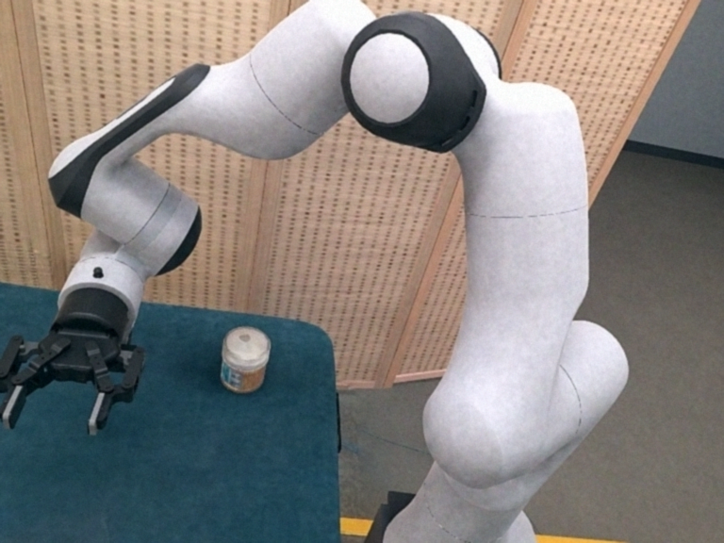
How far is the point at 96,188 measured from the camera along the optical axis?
0.663 m

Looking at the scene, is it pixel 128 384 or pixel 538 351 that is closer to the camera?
pixel 538 351

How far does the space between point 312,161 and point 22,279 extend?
0.809m

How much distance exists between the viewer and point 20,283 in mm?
1517

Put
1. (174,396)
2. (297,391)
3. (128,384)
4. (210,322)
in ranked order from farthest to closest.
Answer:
1. (210,322)
2. (297,391)
3. (174,396)
4. (128,384)

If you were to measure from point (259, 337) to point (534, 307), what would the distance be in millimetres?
526

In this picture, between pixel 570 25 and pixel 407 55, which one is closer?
pixel 407 55

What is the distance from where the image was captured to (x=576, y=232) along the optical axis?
1.667 feet

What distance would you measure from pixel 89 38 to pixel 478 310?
1.017 metres

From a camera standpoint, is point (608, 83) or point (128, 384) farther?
point (608, 83)

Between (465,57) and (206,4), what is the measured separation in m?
0.848

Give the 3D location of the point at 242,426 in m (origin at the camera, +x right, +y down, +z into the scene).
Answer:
(-0.180, 0.234, 0.892)

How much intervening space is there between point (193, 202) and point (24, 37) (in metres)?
0.693

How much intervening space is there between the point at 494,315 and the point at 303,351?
1.866 ft

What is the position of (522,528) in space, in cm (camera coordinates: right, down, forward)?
(20.6, 32.9, 75.9)

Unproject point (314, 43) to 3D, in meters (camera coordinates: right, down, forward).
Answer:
(-0.043, -0.207, 0.537)

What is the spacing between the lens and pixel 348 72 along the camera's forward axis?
0.477 metres

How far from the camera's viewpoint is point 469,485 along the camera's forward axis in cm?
52.6

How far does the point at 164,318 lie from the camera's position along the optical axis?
1.030 metres

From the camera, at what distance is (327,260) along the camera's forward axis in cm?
159.3

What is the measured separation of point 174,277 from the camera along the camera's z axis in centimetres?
154.9

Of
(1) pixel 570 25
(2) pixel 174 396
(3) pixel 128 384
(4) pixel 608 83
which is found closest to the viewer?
(3) pixel 128 384

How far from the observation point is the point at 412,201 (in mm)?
1534
